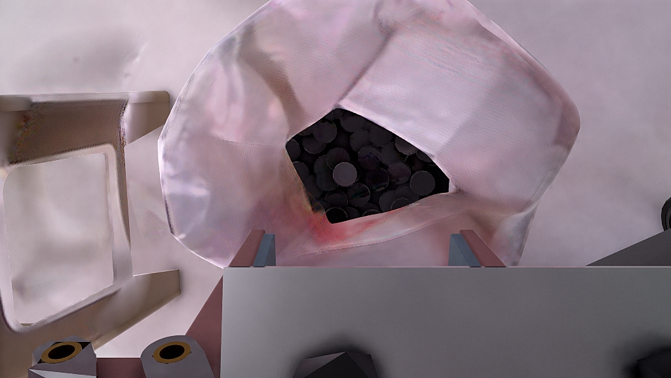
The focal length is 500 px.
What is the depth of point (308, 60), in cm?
41.3
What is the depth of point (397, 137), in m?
0.68
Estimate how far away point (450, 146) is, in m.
0.46
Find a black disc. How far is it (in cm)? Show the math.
Location: (420, 184)
Endpoints: (413, 174), (431, 192)
Apparent size = sqrt((431 - 413)**2 + (192 - 174)**2) = 25 px
Actual size ~ 3.5 cm
Distance from the camera = focal length * actual size / apparent size = 500 * 3.5 / 25 = 70.0 cm
